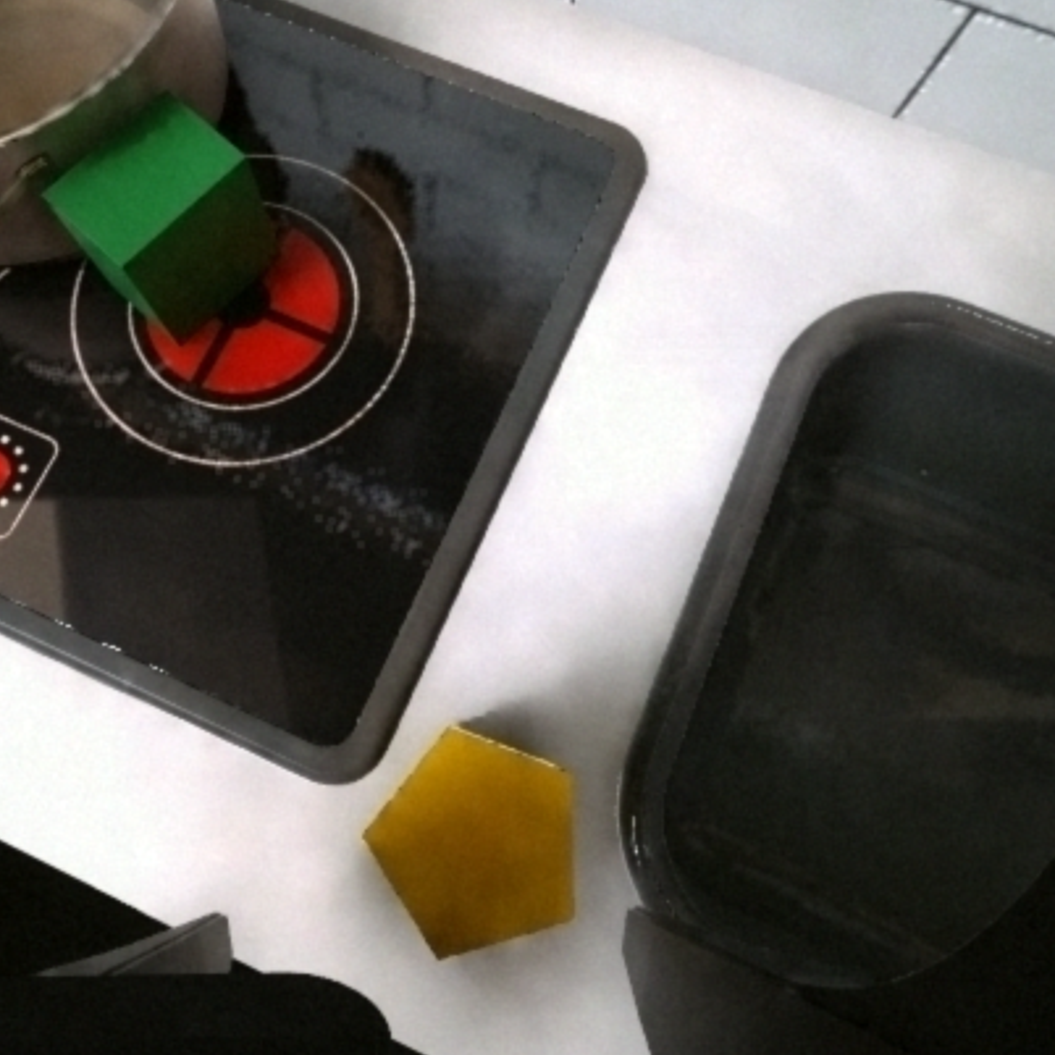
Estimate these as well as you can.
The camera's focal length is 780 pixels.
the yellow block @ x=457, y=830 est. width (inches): 1.5
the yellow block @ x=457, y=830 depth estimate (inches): 5.6
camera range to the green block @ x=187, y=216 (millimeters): 172
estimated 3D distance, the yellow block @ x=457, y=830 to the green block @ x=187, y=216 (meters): 0.141
